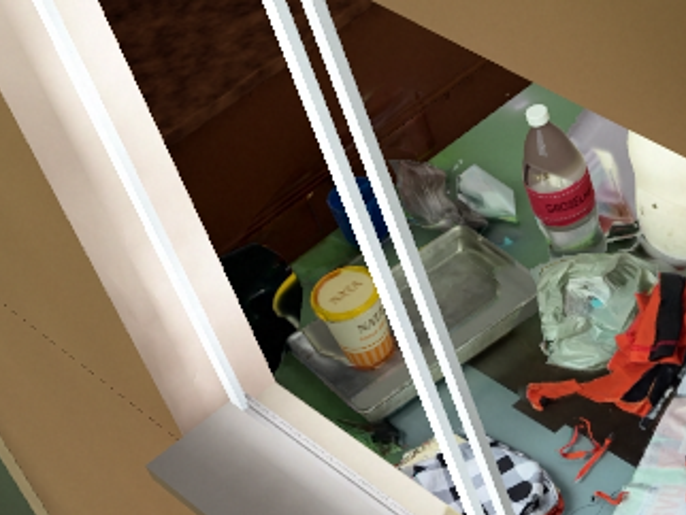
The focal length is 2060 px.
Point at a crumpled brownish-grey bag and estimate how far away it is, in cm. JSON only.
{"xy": [410, 177], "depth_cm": 313.8}
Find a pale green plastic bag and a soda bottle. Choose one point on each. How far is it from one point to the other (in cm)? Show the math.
Pale green plastic bag: pixel (582, 335), depth ≈ 288.3 cm
Soda bottle: pixel (569, 194), depth ≈ 291.6 cm
Difference in the image plane ≈ 20.1 cm
Depth difference = 291.6 - 288.3 = 3.3 cm
Distance = √(difference in the image plane² + depth difference²) = √(20.1² + 3.3²) = 20.4 cm
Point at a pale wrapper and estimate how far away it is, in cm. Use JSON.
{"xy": [471, 181], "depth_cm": 321.0}
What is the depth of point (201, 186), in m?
3.027
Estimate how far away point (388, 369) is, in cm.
297.4
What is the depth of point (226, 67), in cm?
300.5
